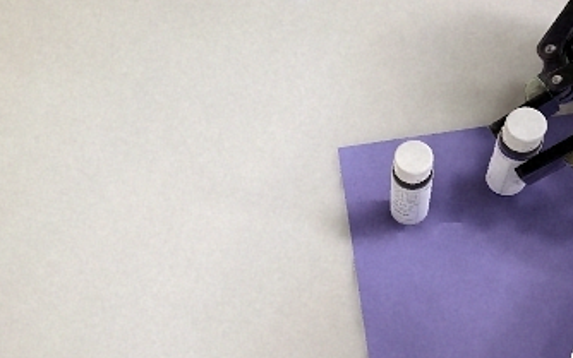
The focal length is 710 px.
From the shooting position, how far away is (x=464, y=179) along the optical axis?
0.475 meters

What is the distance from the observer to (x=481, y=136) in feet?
1.597

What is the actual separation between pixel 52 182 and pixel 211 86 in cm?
13.8

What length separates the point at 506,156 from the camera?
0.409 metres

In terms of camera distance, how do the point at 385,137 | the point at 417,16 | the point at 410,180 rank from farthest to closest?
the point at 417,16 > the point at 385,137 > the point at 410,180

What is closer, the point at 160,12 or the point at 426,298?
the point at 426,298

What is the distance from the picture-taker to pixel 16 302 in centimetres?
47.9

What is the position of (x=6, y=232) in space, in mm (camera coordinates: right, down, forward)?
(-204, 39, 504)

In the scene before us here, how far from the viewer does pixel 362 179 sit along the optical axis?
484 mm

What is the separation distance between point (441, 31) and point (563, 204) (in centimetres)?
15.5

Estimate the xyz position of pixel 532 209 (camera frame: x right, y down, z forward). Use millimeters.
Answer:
(156, 20, 460)

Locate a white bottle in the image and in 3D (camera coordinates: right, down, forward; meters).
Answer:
(503,173), at (0.128, -0.003, 0.428)

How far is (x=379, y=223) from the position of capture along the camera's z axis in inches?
18.44

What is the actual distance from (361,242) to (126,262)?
0.161 m

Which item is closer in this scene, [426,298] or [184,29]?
[426,298]

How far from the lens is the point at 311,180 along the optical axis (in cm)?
49.1

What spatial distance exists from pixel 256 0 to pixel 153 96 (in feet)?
0.369

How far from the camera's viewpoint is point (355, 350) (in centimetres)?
43.8
